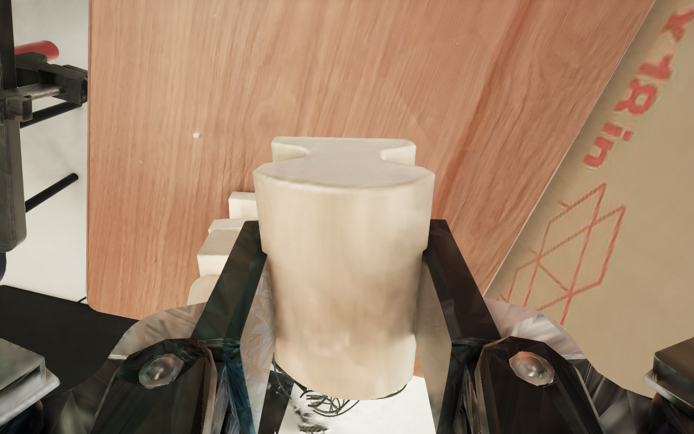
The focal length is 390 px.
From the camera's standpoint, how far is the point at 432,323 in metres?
0.067

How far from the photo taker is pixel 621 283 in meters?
0.267

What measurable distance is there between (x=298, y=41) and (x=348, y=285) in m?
0.226

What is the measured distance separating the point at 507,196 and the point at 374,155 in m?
0.262

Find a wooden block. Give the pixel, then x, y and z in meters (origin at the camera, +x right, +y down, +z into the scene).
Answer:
[314,225], at (-0.005, 0.001, 0.065)

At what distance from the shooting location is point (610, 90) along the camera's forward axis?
292mm

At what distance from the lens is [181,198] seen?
0.997 feet

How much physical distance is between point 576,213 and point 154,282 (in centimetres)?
34.9

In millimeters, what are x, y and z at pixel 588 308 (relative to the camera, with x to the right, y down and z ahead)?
(175, 67, 285)

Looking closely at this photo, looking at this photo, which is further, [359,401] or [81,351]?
[359,401]

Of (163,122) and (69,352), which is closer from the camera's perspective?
(163,122)

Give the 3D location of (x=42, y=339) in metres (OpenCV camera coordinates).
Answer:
(-0.864, 0.347, 1.118)

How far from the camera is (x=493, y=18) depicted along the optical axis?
0.251 m

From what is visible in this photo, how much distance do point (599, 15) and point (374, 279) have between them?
0.912ft

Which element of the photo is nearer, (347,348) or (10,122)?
(347,348)

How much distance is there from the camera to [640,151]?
0.267 m

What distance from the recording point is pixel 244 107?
273mm

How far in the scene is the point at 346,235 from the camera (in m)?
0.065
